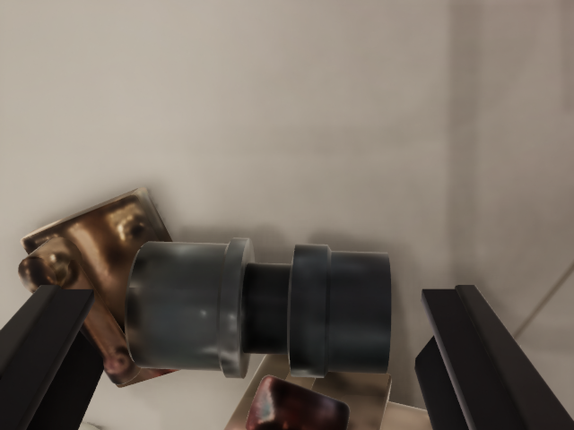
**Point column 117, row 382 or the grey plastic pipe coupling @ column 178, row 295, which one's closer?**
grey plastic pipe coupling @ column 178, row 295

**Work out how far point column 325, row 281 is from the camera's viewpoint. Report lengths in centimetres. Leave out the unit.**
14.2

**Can you measure the grey plastic pipe coupling @ column 178, row 295 to point column 381, row 273 in centimetres? Leave out the unit.**
4.6

**Please compute the straight-line distance between point column 370, row 275 and point column 117, row 382. Report lengths in centimetres. Leave out the unit.**
8.2

**Tell me: point column 41, row 420 or point column 370, row 275, which is nearer the camera?**
point column 41, row 420

**I'd like the distance from the camera to point column 290, row 348. Report lengths in centimetres. Leave out the unit.**
14.2

